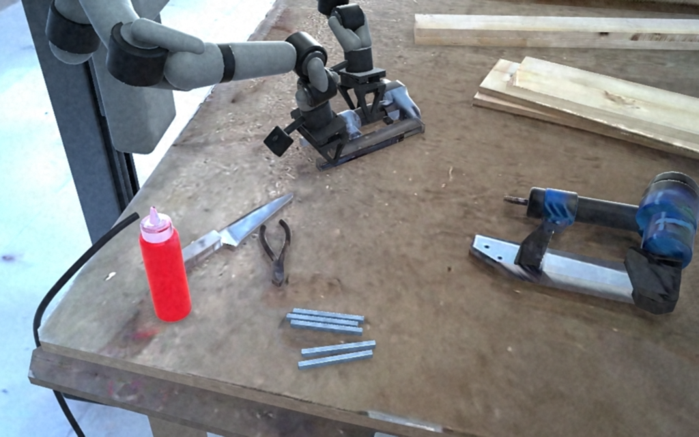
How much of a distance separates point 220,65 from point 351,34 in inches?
16.29

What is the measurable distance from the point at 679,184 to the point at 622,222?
11.2cm

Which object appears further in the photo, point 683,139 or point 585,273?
point 683,139

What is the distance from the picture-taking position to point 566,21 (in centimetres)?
187.9

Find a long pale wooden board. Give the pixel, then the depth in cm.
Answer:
[557,82], 162.0 cm

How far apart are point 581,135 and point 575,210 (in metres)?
0.301

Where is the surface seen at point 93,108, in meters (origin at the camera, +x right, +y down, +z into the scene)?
(-0.542, -0.232, 1.623)

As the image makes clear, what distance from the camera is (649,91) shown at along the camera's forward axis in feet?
5.245

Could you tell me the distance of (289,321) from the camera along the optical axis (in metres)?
1.196

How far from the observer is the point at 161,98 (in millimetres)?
1640

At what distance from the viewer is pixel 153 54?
3.673ft

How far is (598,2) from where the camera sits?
202.2 cm

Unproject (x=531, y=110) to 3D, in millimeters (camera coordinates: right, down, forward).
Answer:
(384, -229, 1618)

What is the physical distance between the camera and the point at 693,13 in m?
2.006

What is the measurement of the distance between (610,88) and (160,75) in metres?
0.945

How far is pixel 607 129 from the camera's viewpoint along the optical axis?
1.565 metres

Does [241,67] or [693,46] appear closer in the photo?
[241,67]

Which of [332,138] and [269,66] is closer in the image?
[269,66]

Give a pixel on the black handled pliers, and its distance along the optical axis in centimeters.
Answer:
(275,264), 127.8 centimeters

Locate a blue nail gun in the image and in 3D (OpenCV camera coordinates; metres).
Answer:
(658, 228), at (0.505, 0.016, 1.252)
